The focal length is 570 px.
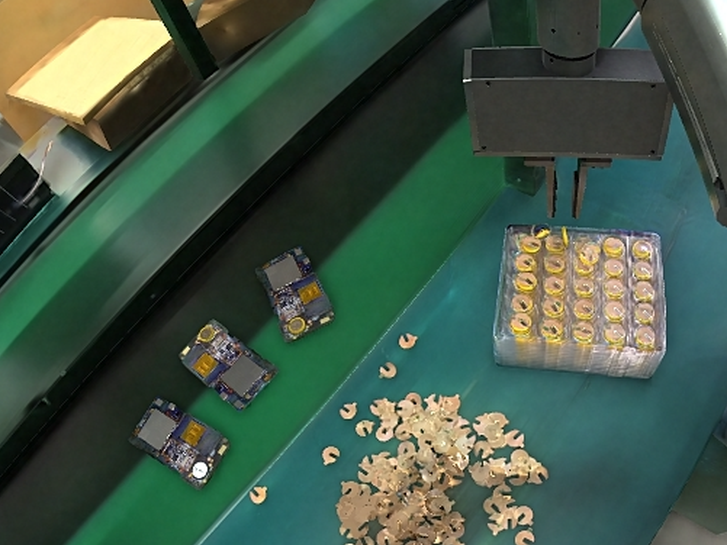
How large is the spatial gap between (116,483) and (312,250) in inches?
15.26

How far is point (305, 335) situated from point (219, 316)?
128 mm

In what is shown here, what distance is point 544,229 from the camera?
0.589 meters

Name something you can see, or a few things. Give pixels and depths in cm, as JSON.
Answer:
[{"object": "dark circuit board", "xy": [189, 454], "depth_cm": 60.2}, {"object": "long green strip", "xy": [402, 194], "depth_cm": 75.9}]

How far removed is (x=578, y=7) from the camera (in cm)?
33.7

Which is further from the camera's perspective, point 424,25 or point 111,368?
point 424,25

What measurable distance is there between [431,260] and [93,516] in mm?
519

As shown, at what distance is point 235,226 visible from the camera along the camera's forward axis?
0.796 meters

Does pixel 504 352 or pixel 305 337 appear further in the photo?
pixel 305 337

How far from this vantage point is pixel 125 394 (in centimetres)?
67.7

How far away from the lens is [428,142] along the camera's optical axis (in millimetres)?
805

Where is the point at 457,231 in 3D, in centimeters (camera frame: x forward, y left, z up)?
(70.5, -11.8, 5.2)

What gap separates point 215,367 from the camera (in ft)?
2.164

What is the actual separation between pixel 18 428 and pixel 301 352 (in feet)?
1.403

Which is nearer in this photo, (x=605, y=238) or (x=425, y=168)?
(x=605, y=238)

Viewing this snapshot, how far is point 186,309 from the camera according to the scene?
28.86 inches

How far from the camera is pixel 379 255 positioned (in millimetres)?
710

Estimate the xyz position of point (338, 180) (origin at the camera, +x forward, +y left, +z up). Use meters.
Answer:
(0.802, 0.034, 0.131)
